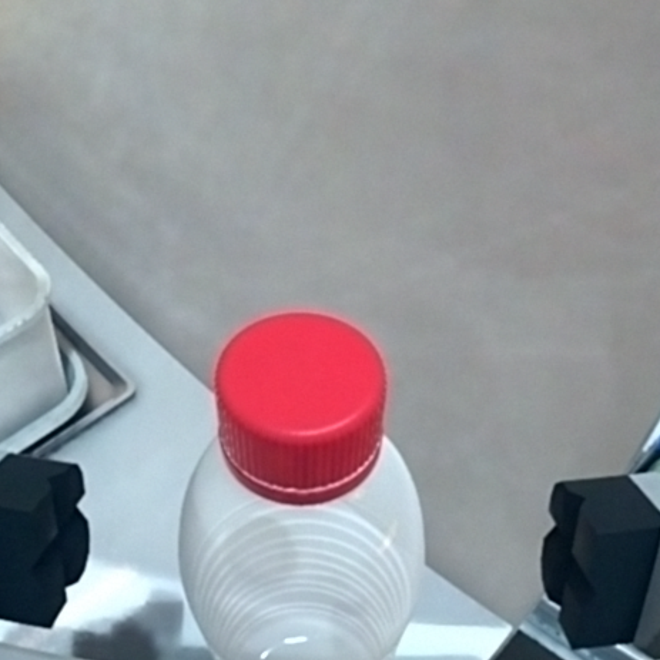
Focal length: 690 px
which nearer the spot at pixel <426, 44> or the spot at pixel <2, 281>	spot at pixel <426, 44>
spatial distance the spot at pixel <302, 384> to the spot at pixel <426, 466> (inches)	6.7
the spot at pixel <198, 12> camera depth (inches)	8.8
measured depth of the spot at pixel <204, 104> (inches)	9.9
far object the spot at pixel <302, 384> vs the spot at pixel <545, 402>	spot at pixel <545, 402>
